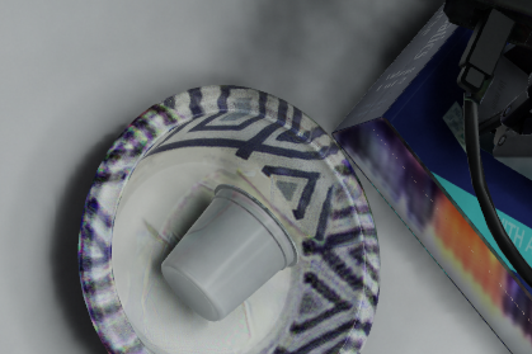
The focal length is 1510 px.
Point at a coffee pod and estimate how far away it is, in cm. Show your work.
Location: (231, 240)
Opposite edges: (194, 224), (259, 288)
Apparent size = sqrt((259 - 194)**2 + (288 - 224)**2) = 91 px
True size ~ 4.1 cm
Depth = focal length * true size / apparent size = 1510 * 4.1 / 91 = 68.0 cm
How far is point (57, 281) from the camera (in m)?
0.659
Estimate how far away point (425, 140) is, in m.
0.736
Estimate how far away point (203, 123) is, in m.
0.688
